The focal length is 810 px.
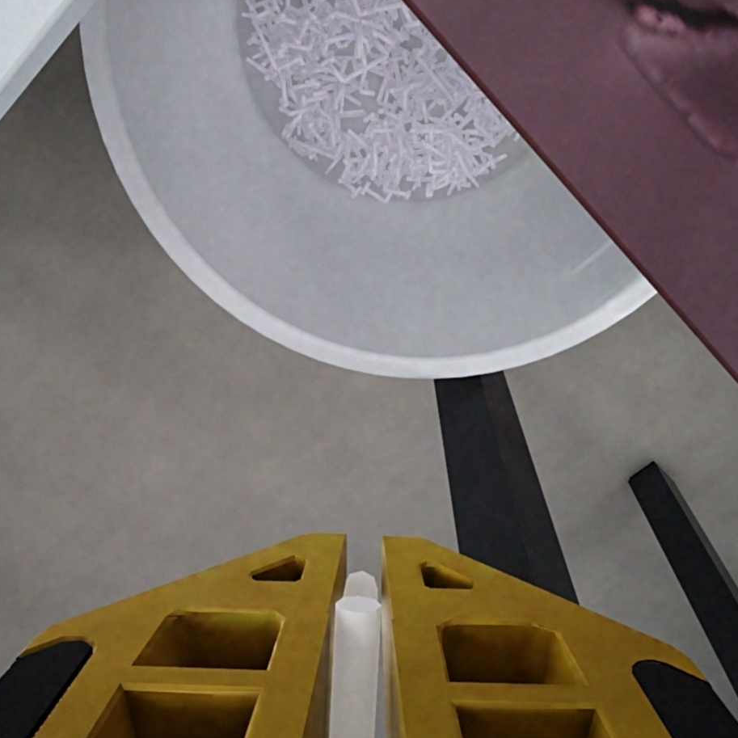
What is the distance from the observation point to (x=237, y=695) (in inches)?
2.49

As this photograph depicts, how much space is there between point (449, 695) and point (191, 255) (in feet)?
1.651

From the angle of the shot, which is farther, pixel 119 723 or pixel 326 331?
pixel 326 331

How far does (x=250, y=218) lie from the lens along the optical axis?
0.652m

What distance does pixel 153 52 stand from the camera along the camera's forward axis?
564 mm

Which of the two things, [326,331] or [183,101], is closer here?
[326,331]

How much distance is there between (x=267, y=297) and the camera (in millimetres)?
575

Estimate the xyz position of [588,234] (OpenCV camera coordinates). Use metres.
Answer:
(0.173, -0.107, 0.641)

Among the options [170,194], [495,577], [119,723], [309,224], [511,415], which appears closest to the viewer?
[119,723]

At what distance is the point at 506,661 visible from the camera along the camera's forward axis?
0.254 feet

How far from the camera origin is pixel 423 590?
80 millimetres

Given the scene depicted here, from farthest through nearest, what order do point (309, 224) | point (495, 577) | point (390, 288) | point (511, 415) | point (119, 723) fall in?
point (309, 224) → point (390, 288) → point (511, 415) → point (495, 577) → point (119, 723)

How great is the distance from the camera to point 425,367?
57.5 cm

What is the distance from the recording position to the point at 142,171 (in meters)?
0.517

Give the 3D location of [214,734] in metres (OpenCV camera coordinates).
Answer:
(-0.013, 0.030, 0.066)

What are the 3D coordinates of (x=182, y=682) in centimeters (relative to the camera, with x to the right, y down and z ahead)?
(-1.5, 2.5, 6.4)

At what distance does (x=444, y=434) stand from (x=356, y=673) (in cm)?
50.5

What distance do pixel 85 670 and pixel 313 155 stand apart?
0.755 meters

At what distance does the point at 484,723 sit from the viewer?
63mm

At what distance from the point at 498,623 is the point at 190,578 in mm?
31

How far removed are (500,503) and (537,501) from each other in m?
0.041

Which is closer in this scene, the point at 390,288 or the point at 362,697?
the point at 362,697
